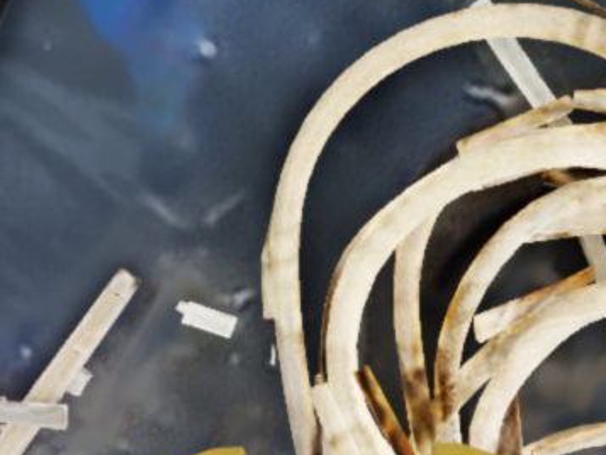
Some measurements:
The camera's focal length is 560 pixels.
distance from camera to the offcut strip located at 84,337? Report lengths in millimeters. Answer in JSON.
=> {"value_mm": 199}
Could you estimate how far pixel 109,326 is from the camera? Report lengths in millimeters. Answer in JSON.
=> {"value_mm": 200}
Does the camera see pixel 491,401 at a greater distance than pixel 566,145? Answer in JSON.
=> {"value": true}
